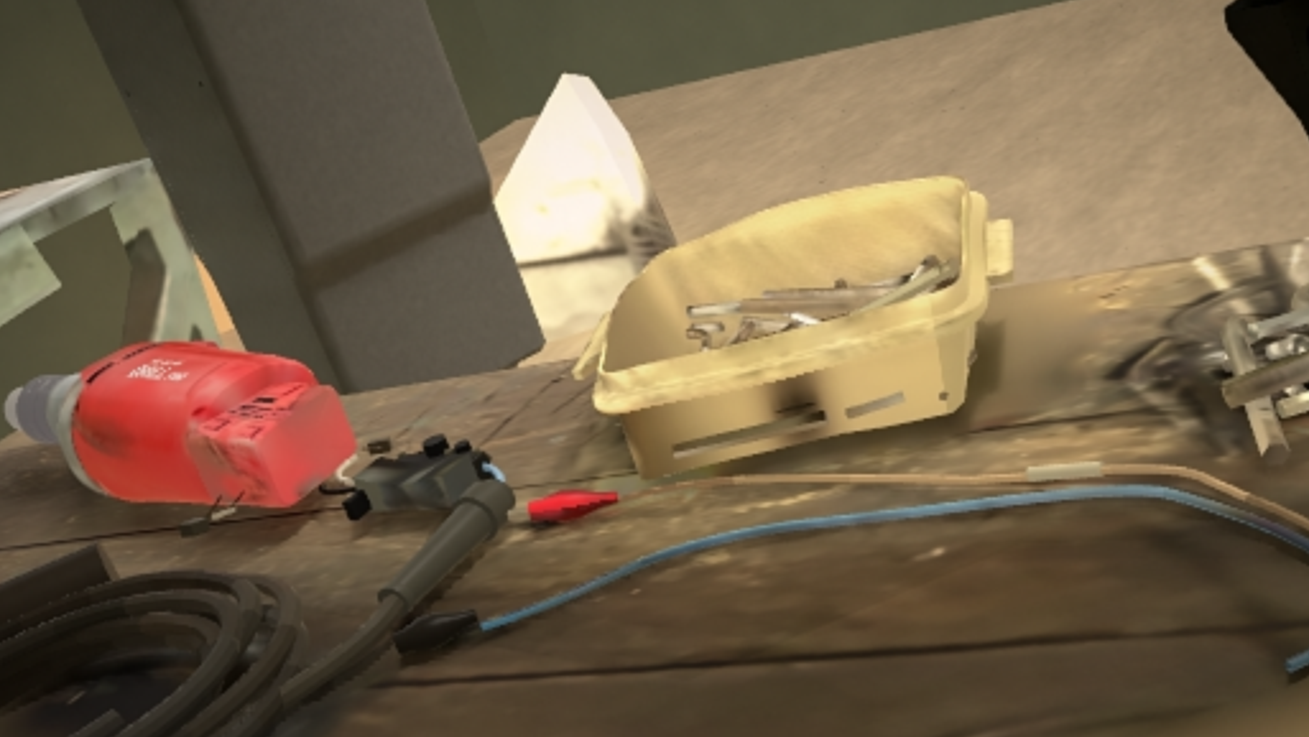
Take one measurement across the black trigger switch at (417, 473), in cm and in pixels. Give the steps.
True size ≈ 5.7 cm
Endpoints: (352, 481), (482, 467)
Size in the image = √((482 - 352)² + (481 - 467)²) = 131 px
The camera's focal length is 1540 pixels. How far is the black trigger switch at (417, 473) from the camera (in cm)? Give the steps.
Depth = focal length × true size / size in the image = 1540 × 5.7 / 131 = 67.0 cm
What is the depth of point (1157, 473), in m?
0.504
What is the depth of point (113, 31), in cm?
101.0
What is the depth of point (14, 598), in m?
0.628
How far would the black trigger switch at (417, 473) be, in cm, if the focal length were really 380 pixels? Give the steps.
Depth = focal length × true size / size in the image = 380 × 5.7 / 131 = 16.5 cm
